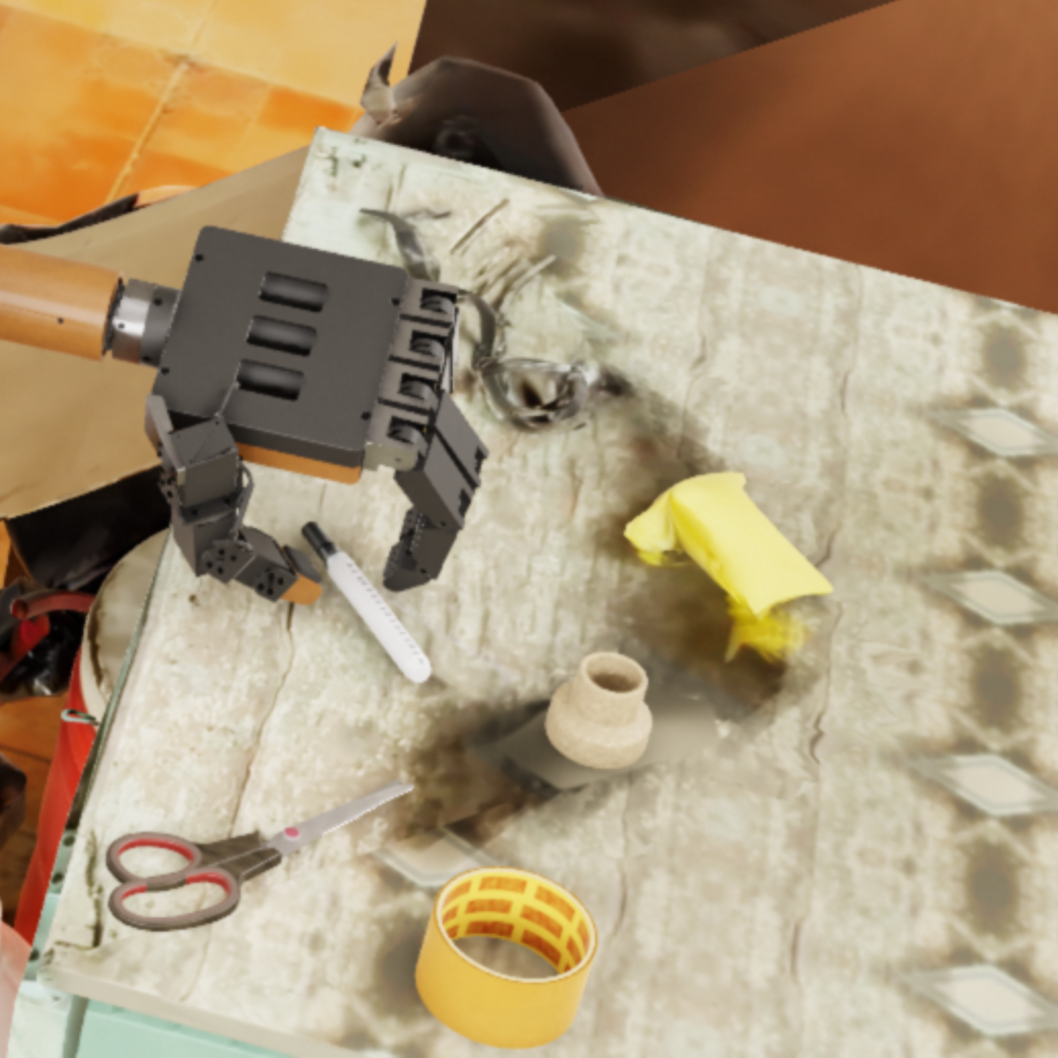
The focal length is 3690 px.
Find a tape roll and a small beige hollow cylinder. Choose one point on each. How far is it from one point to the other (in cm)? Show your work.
Tape roll: pixel (465, 910), depth: about 184.7 cm
Small beige hollow cylinder: pixel (582, 712), depth: about 198.5 cm
Gap across the image: about 11.3 cm
Depth gap = 198.5 - 184.7 = 13.8 cm
Distance = sqrt(gap across the image^2 + depth gap^2) = sqrt(11.3^2 + 13.8^2) = 17.8 cm
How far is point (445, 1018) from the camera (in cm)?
180.3
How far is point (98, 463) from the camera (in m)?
2.46
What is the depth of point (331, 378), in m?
1.98
